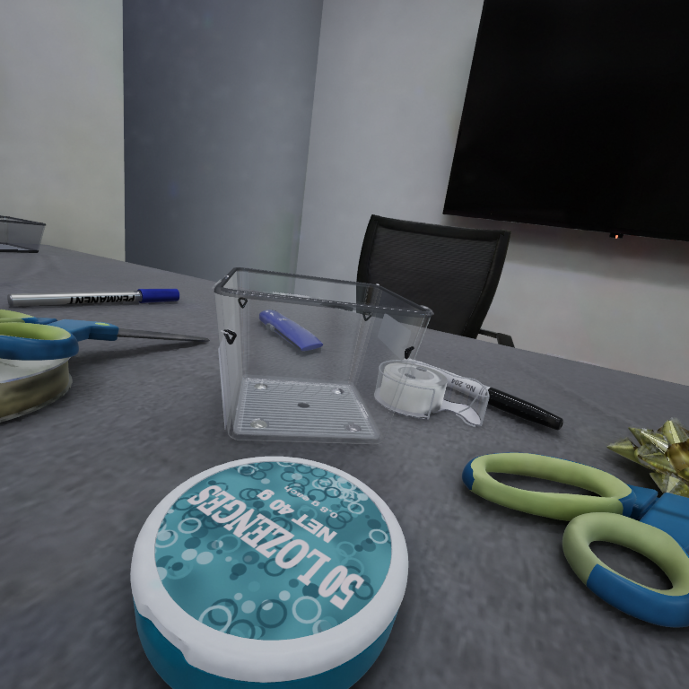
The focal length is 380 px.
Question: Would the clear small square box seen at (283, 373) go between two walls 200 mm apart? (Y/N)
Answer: Y

